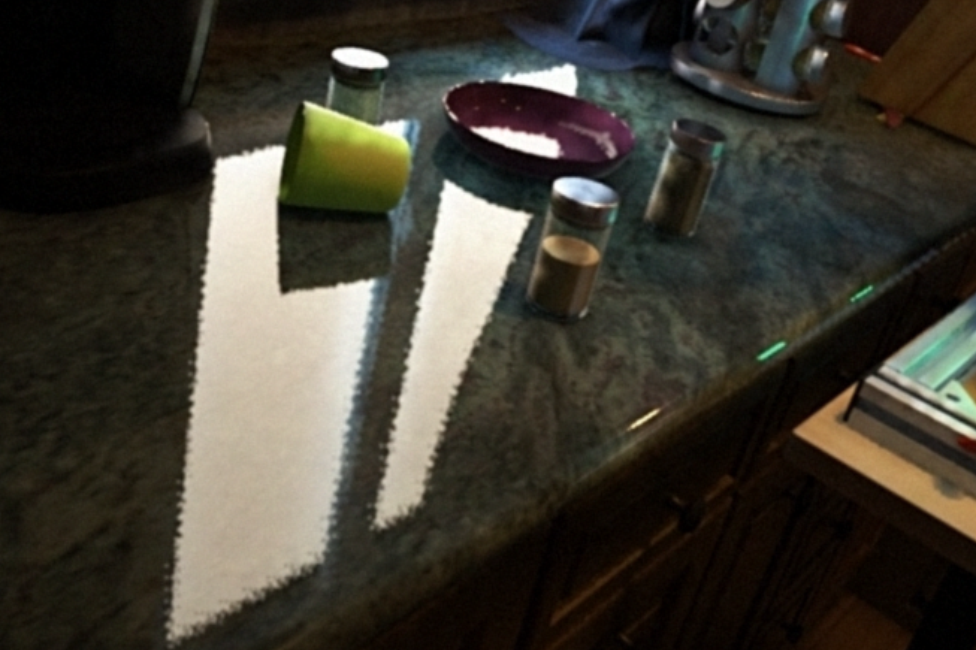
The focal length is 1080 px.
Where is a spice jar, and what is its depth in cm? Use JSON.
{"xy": [555, 299], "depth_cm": 73.3}
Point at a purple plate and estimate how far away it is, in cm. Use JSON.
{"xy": [531, 118], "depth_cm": 108.0}
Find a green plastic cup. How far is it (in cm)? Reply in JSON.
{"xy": [340, 174], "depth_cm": 78.2}
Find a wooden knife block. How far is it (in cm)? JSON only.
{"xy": [952, 65], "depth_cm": 129.6}
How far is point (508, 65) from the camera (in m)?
1.228
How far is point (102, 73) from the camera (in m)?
0.894
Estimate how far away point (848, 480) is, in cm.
74.2
